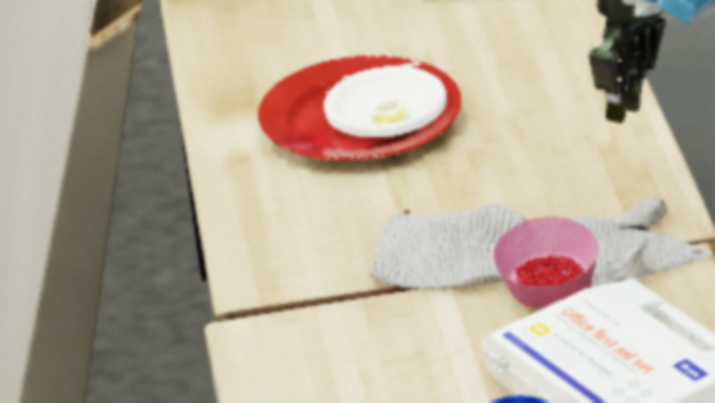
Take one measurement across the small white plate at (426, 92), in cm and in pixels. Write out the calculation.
Real span ≈ 15.7 cm
Edge pixels: (323, 102), (446, 102)
Span in pixels = 446 - 323 = 123 px
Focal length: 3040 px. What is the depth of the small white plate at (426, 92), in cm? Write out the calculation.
Distance from the camera = focal length × real span / span in pixels = 3040 × 15.7 / 123 = 388.0 cm
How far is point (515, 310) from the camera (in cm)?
345.2
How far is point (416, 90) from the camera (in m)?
3.877
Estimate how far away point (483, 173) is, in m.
3.720
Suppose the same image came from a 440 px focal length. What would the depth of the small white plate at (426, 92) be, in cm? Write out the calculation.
Distance from the camera = focal length × real span / span in pixels = 440 × 15.7 / 123 = 56.2 cm
